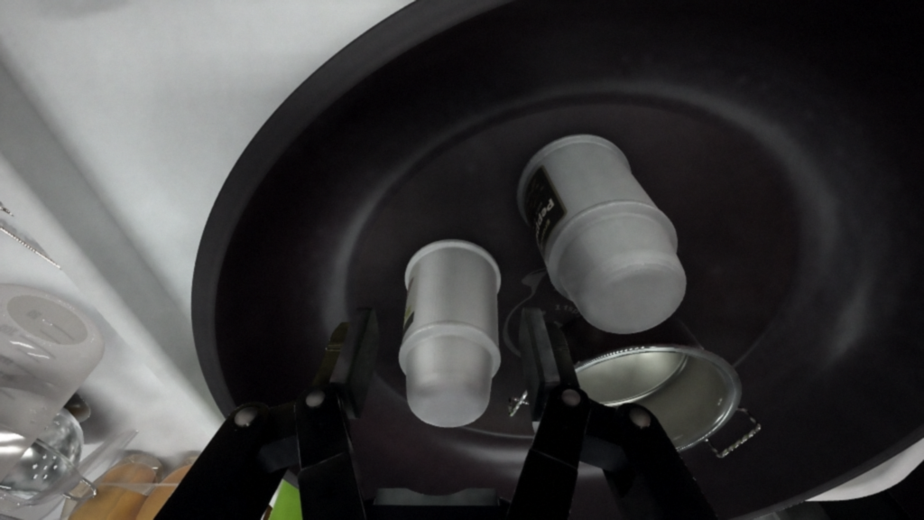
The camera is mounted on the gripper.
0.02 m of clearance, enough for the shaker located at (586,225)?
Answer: No
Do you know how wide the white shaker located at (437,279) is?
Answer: 0.036 m
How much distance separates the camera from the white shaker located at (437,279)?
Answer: 0.152 m
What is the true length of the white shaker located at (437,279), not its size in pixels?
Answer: 0.078 m
